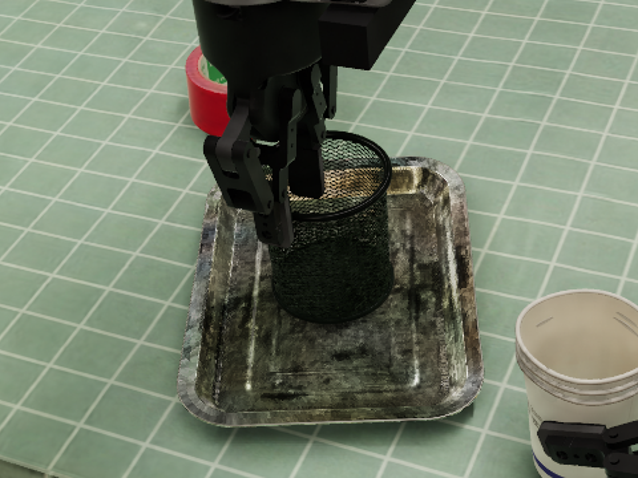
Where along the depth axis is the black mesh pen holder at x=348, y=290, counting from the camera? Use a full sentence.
The photo places the black mesh pen holder at x=348, y=290 at a depth of 78.6 cm.
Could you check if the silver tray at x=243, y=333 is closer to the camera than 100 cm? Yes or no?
yes
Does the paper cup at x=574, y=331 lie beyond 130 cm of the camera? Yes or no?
no
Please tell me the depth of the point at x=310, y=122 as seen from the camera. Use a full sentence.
The photo places the point at x=310, y=122 at a depth of 71.6 cm.
